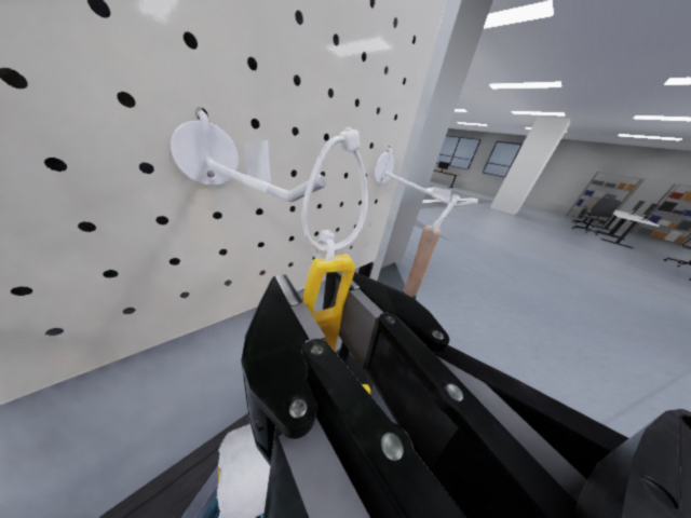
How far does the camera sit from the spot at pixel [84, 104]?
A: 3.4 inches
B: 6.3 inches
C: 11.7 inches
A
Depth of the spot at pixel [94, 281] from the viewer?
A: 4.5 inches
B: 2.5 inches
A
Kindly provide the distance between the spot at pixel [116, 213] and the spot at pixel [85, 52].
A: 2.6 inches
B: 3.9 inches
A
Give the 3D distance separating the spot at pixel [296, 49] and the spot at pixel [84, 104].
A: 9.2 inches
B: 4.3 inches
B
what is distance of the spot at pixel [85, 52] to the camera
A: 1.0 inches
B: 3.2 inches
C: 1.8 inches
B
